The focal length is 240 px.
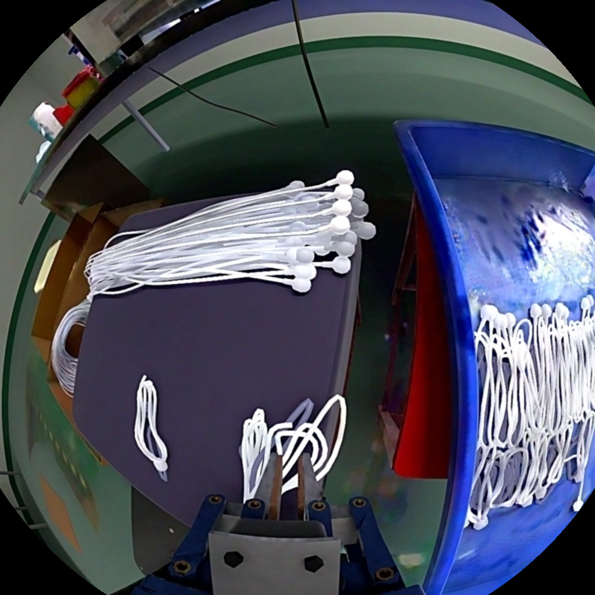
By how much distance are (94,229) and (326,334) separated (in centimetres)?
91.8

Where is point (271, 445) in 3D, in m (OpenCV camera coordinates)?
(-0.018, 0.104, 0.148)

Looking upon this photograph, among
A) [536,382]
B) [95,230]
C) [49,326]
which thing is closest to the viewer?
[536,382]

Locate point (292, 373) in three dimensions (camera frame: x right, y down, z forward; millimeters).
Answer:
(-4, 62, 192)

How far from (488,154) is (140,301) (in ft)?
1.657

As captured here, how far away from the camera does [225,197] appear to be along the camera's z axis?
0.946 feet

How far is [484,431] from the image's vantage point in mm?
165

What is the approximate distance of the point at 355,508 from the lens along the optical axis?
2.98 inches

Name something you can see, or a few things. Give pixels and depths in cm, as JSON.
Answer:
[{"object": "looped white cords", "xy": [570, 329], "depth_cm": 14.9}, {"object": "cardboard box", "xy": [52, 308], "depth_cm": 74.6}]

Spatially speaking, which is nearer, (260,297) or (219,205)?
(260,297)

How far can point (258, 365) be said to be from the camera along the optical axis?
7.96 inches

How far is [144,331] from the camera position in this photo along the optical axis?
254 mm

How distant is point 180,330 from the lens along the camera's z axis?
238 mm

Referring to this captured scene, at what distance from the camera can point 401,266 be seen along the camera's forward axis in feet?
1.592

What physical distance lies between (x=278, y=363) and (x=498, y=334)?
0.222 meters

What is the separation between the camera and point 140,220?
33.8 cm

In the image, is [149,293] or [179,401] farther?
[149,293]

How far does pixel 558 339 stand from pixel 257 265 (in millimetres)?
346
